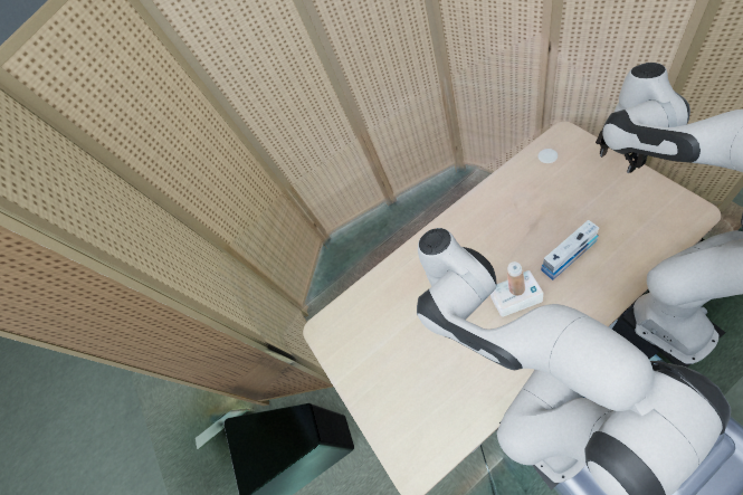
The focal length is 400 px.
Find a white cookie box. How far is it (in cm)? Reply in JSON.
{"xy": [570, 244], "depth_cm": 131.1}
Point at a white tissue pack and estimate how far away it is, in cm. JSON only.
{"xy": [502, 304], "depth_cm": 127.7}
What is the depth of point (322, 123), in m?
1.922
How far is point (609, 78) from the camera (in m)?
1.603
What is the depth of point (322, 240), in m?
2.479
